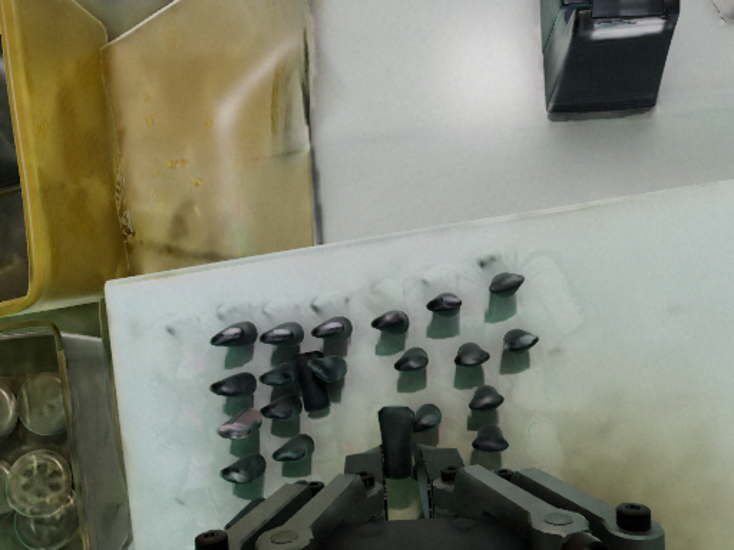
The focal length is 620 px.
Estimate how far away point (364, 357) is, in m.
0.268
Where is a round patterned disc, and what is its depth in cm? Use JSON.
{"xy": [37, 481], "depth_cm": 36.1}
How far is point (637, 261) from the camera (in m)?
0.257
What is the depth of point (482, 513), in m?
0.140
